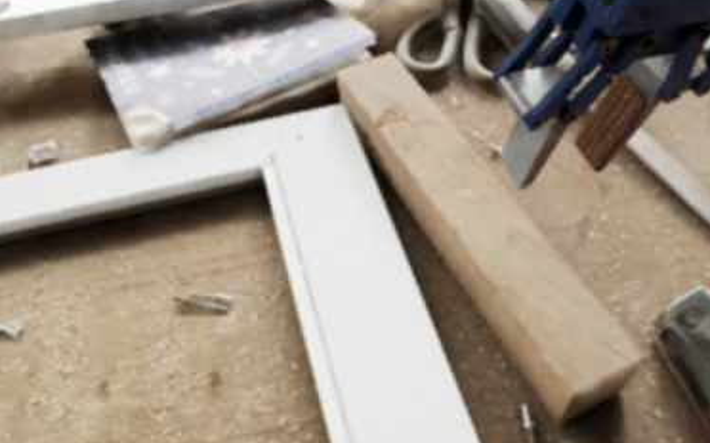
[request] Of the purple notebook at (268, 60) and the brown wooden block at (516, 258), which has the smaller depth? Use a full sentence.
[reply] Between the purple notebook at (268, 60) and the brown wooden block at (516, 258), the lens is nearest to the brown wooden block.
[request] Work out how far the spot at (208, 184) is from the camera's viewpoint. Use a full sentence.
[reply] The distance between the lens and the spot at (208, 184) is 49.4 centimeters.
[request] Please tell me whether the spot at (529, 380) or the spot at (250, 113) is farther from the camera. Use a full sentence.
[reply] Of the spot at (529, 380) and the spot at (250, 113), the one sitting further away is the spot at (250, 113).
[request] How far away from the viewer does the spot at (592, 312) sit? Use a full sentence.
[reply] Seen from the camera, the spot at (592, 312) lies at a depth of 40.0 centimeters.
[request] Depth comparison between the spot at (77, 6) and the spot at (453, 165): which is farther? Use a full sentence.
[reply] In this photo, of the spot at (77, 6) and the spot at (453, 165), the more distant one is the spot at (77, 6).
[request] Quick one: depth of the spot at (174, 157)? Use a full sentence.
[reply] Along the camera's viewing axis, the spot at (174, 157) is 50.0 centimeters out.
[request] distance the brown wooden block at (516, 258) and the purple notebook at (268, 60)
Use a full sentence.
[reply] As the crow flies, the brown wooden block at (516, 258) to the purple notebook at (268, 60) is 25.8 centimeters.
